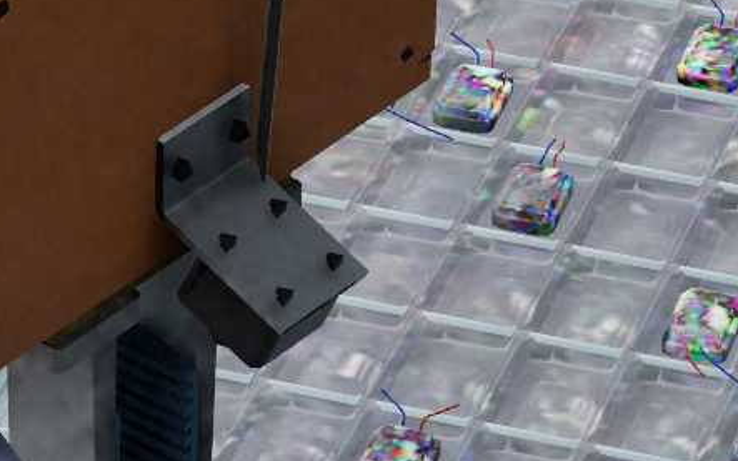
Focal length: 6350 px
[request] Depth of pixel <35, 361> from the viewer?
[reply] ~4.2ft
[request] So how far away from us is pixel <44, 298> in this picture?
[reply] ~4.1ft
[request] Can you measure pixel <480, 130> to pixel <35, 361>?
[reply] ~0.8ft
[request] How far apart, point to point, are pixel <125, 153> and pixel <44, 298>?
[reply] ~0.1ft
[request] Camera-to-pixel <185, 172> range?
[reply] ~4.1ft
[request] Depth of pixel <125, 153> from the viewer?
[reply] ~4.1ft
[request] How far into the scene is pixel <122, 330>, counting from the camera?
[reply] ~4.2ft
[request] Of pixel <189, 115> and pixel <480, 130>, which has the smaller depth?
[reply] pixel <189, 115>
